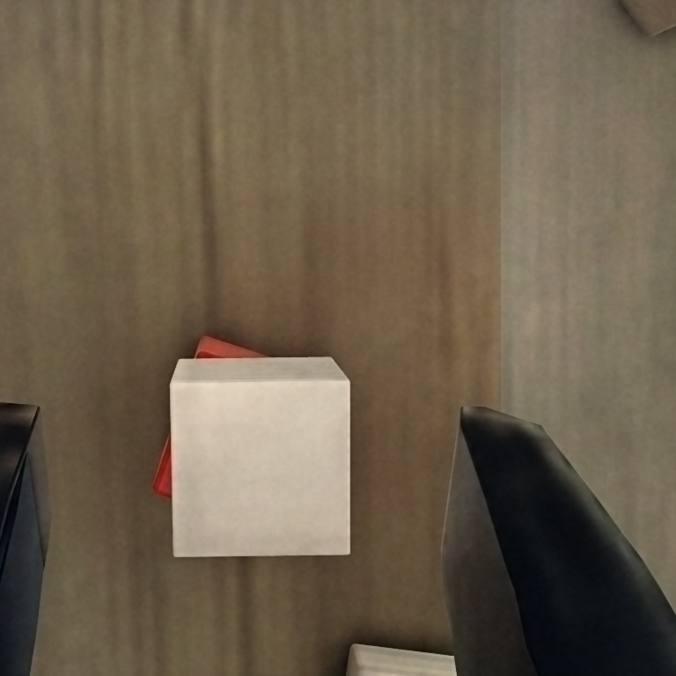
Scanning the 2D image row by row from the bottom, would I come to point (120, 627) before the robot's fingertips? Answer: yes
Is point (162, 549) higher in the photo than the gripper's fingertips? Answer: no
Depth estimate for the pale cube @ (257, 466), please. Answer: about 0.162m
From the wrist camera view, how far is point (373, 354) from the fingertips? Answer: about 0.090m
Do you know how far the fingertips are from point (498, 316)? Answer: about 0.102m
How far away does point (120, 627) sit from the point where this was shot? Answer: about 0.224m
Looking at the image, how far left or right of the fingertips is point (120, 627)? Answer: left: 0.026m
